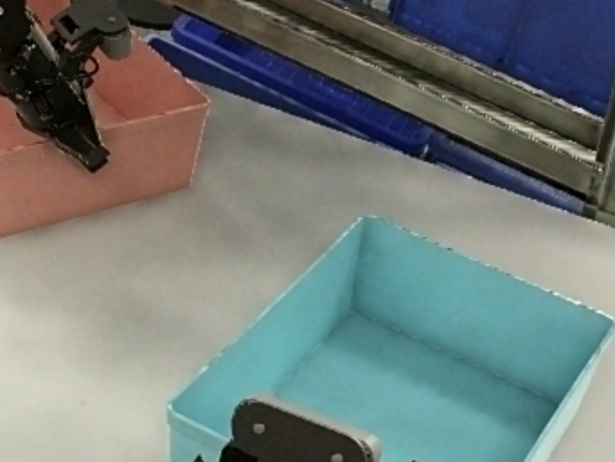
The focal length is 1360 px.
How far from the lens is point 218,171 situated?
1.398 metres

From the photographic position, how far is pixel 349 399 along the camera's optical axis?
113.4cm

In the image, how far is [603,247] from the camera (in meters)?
1.382

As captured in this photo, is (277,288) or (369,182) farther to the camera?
(369,182)

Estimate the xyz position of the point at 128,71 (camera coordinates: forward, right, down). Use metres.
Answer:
(1.425, -0.189, -0.169)

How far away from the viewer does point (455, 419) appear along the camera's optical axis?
113.3cm

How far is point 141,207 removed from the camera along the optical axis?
4.350ft

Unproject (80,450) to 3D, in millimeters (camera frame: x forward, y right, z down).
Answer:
(1047, -176, 170)

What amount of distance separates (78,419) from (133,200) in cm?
31.2

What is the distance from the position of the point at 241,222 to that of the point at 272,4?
0.297m

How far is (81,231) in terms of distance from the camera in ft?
4.202

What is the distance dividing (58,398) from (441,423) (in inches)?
12.41

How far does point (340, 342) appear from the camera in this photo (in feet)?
3.920

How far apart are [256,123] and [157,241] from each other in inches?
10.12

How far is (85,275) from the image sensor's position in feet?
4.020

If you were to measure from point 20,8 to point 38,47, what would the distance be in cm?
4.9

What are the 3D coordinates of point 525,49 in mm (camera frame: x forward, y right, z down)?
(1482, 238, -198)

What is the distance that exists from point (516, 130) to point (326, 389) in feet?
1.439

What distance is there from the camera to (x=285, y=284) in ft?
4.121
